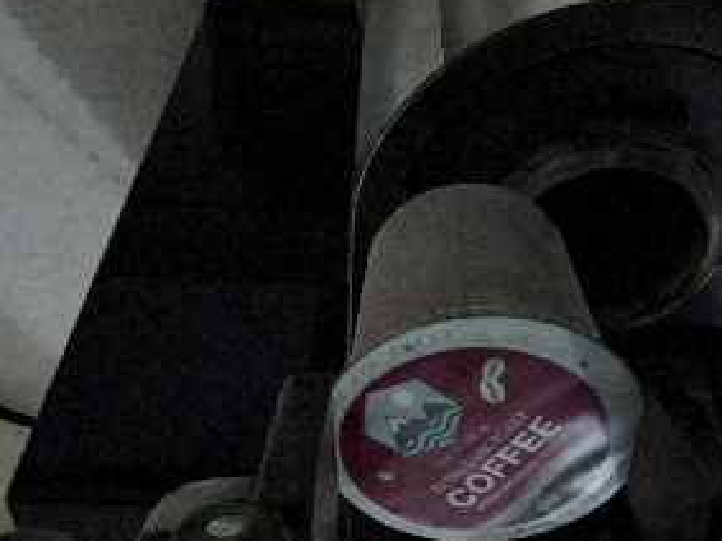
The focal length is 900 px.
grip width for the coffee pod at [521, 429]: 4.4cm.
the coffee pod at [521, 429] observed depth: 13.2cm.
